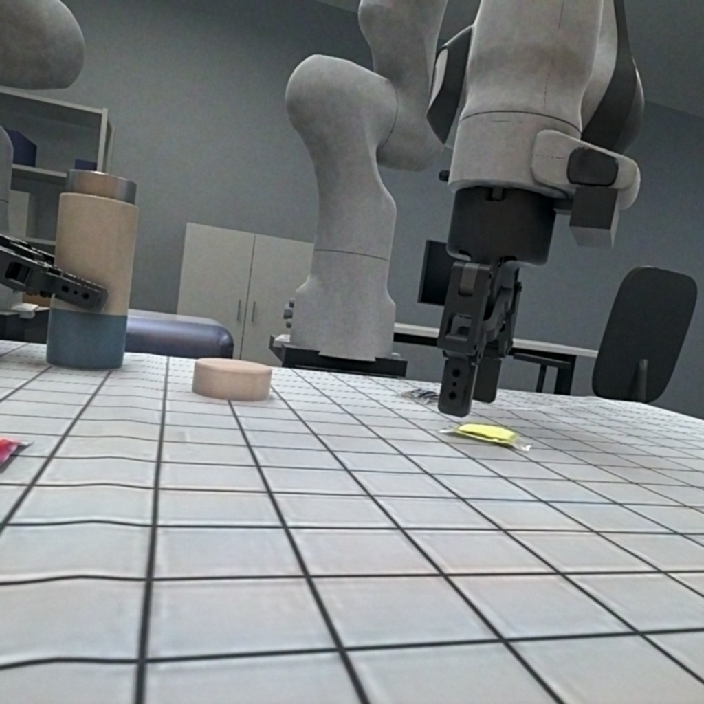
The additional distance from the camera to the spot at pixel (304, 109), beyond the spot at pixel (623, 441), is 21.4 cm.
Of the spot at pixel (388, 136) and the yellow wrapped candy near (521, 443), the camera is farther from the spot at pixel (388, 136).
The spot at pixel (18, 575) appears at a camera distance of 16.0 cm.
